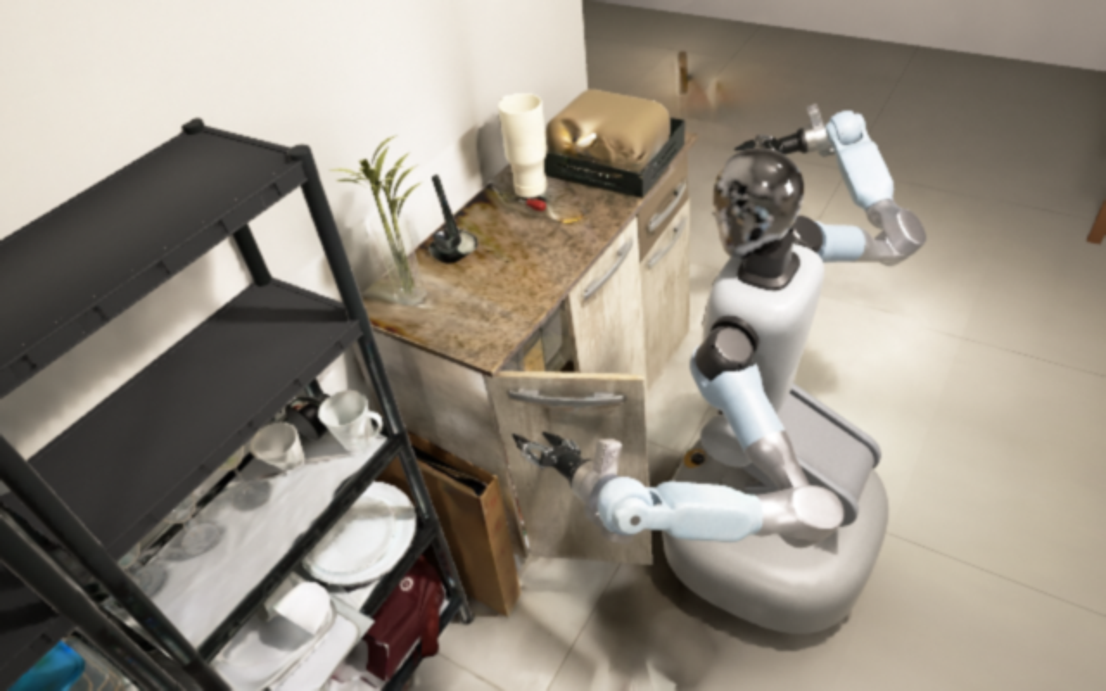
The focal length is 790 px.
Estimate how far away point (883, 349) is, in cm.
283.7
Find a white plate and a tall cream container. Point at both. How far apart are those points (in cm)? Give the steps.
White plate: pixel (401, 536), depth ≈ 185.8 cm
Tall cream container: pixel (529, 166), depth ≈ 201.5 cm
Offset in the image plane ≈ 94.8 cm
Depth offset = 201.5 - 185.8 = 15.7 cm
Straight-line distance = √(offset in the image plane² + depth offset²) = √(94.8² + 15.7²) = 96.1 cm
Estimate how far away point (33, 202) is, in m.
1.178
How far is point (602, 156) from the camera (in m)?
2.048
